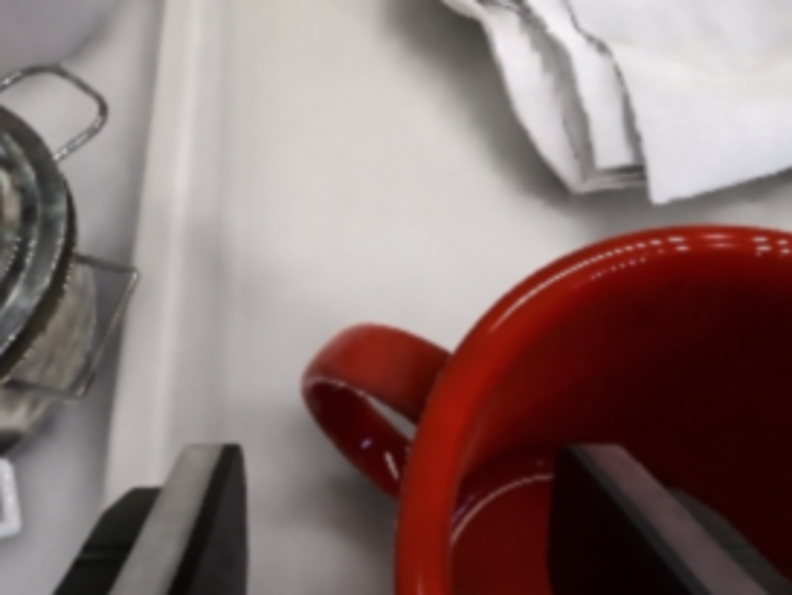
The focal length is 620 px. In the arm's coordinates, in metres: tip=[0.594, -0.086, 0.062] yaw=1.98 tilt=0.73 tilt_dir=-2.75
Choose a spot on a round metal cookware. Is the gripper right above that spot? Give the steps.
Round metal cookware: at (53, 204)
Where the gripper would land: (371, 566)
Gap right in the image ≈ -0.071 m
Gap up in the image ≈ 0.071 m
Image right, in the arm's axes = (cos(yaw), sin(yaw)) = (cos(1.98), sin(1.98)) = (-0.398, 0.917)
Image up, in the arm's axes = (-sin(yaw), cos(yaw)) = (-0.917, -0.398)
Move = gap right · image right + gap up · image up = -0.071 · (-0.398, 0.917) + 0.071 · (-0.917, -0.398) = (-0.037, -0.093) m
Target = tip + move = (0.594, -0.086) + (-0.037, -0.093) = (0.557, -0.179) m
Length of the move = √((-0.037)² + (-0.093)²) = 0.100 m
Lined up (within 0.02 m)? 0.100 ≥ 0.02, so no
